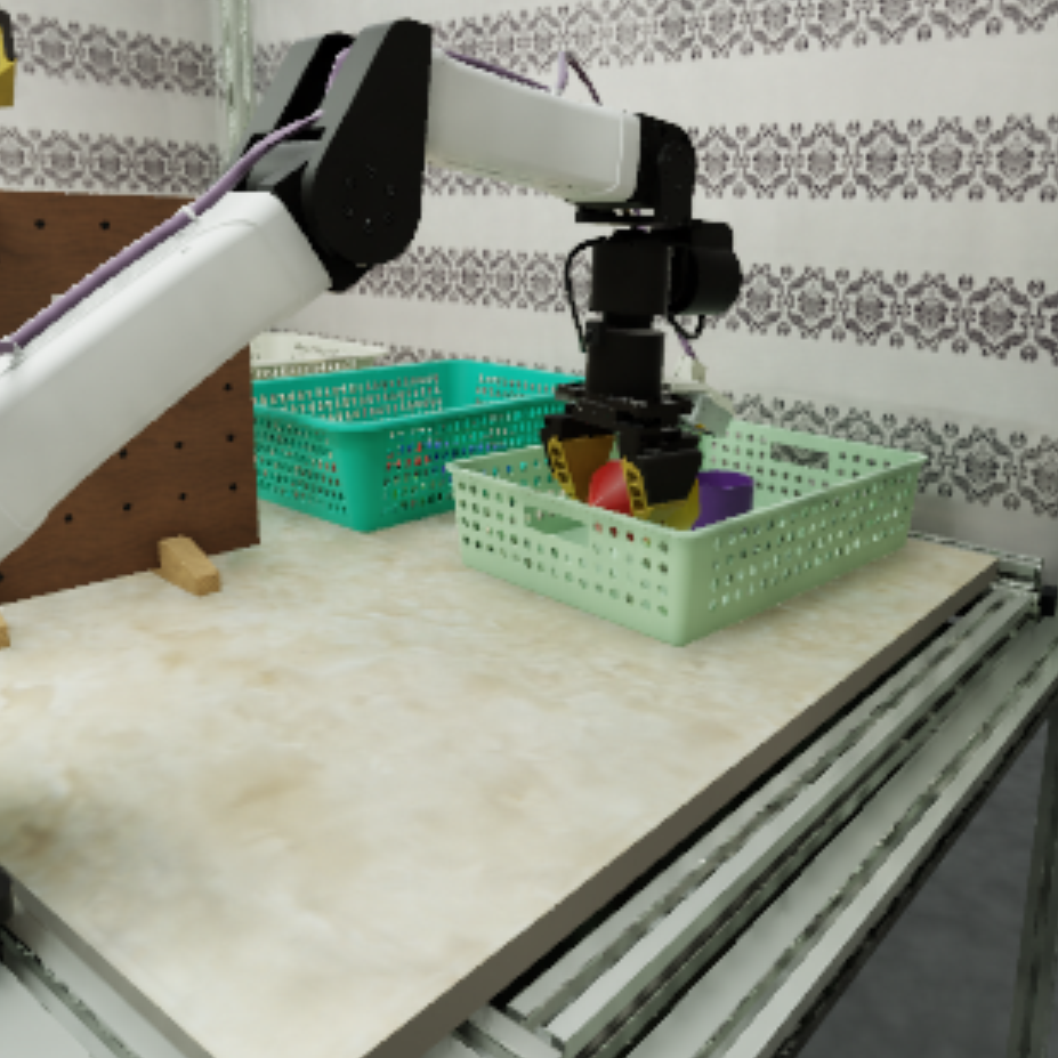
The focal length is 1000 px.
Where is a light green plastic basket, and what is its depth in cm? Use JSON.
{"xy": [761, 573], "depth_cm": 70.5}
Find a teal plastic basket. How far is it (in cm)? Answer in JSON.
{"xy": [368, 515], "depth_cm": 86.4}
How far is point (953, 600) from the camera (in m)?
0.77
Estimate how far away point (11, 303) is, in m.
0.65
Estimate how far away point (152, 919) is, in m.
0.39
